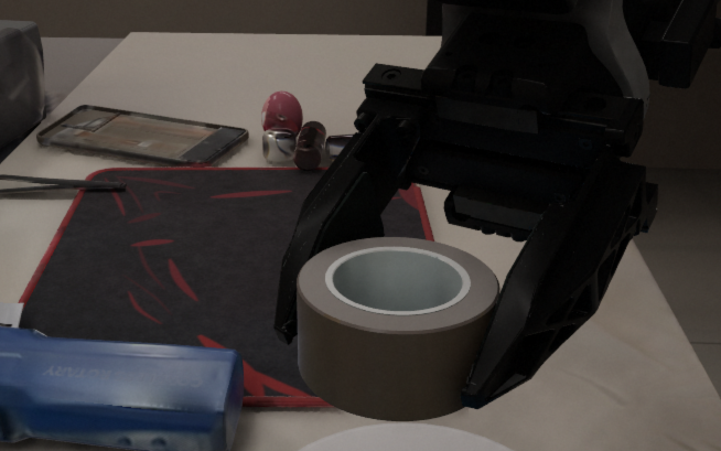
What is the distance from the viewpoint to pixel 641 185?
0.779 feet

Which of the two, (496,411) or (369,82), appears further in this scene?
(496,411)

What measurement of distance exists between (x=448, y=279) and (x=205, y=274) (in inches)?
9.61

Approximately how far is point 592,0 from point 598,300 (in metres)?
0.081

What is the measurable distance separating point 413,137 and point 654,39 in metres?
0.077

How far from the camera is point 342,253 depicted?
0.765ft

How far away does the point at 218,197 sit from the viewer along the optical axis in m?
0.537

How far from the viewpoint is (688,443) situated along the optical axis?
350 millimetres

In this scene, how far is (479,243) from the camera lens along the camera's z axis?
49.8cm

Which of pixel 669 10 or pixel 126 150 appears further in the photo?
pixel 126 150

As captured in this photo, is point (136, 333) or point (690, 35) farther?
point (136, 333)

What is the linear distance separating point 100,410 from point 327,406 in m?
0.091

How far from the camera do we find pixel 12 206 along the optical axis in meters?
0.529

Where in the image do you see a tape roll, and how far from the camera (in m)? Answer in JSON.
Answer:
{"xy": [429, 331], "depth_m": 0.199}

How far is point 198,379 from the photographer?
323 mm

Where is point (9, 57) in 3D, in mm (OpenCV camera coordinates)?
(-248, -118, 618)

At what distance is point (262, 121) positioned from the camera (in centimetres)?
61.3

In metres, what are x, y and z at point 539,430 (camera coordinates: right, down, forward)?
(0.069, 0.080, 0.354)
